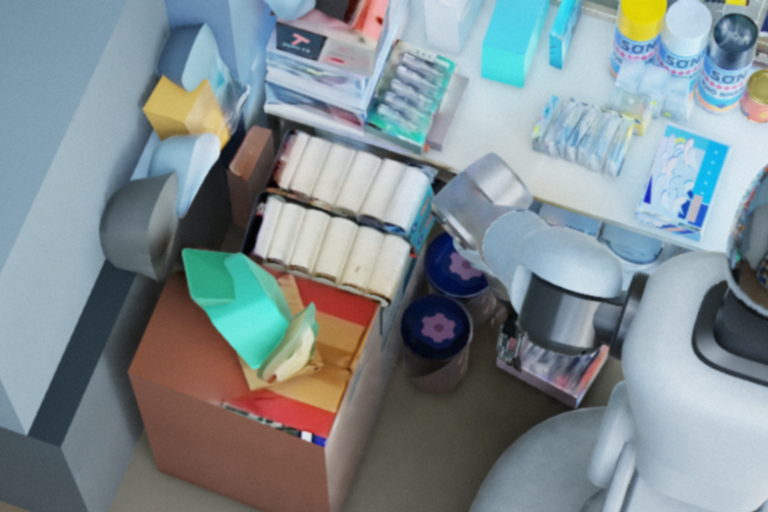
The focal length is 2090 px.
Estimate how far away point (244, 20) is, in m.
2.872
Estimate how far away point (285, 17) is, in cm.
282.1
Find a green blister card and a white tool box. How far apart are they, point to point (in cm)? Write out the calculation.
Green blister card: pixel (412, 71), depth: about 302.8 cm
White tool box: pixel (325, 72), depth: about 294.5 cm
Gap in the image plane: about 12.5 cm
Depth gap = 302.8 - 294.5 = 8.3 cm
Distance = sqrt(gap in the image plane^2 + depth gap^2) = sqrt(12.5^2 + 8.3^2) = 15.0 cm
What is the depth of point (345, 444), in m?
3.013
